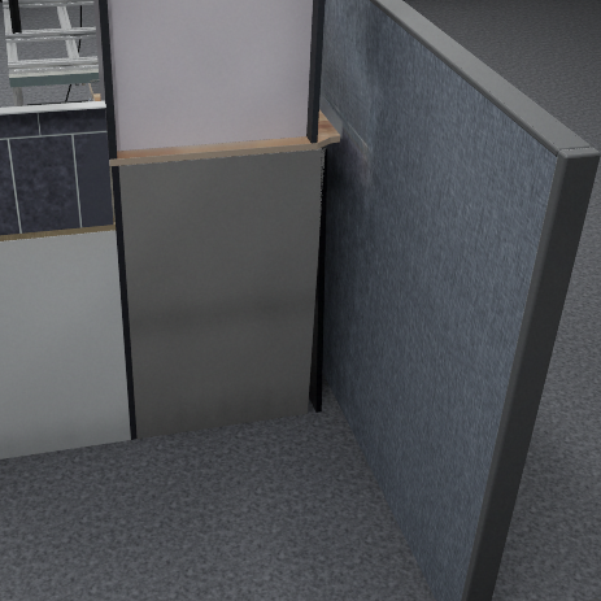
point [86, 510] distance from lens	1.67 m
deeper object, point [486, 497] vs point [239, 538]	Point [239, 538]
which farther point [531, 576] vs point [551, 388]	Point [551, 388]
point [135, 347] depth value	1.72 m
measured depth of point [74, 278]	1.61 m
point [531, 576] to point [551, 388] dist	0.54 m
